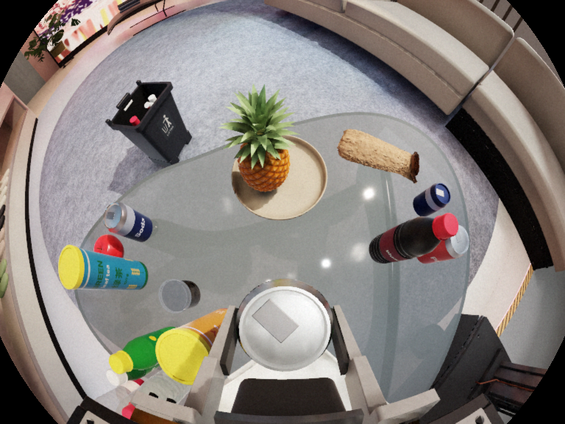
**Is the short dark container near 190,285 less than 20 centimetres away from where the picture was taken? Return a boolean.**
False

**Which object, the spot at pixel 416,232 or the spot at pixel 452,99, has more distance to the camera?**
The spot at pixel 452,99

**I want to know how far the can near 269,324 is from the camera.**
~10.2 centimetres

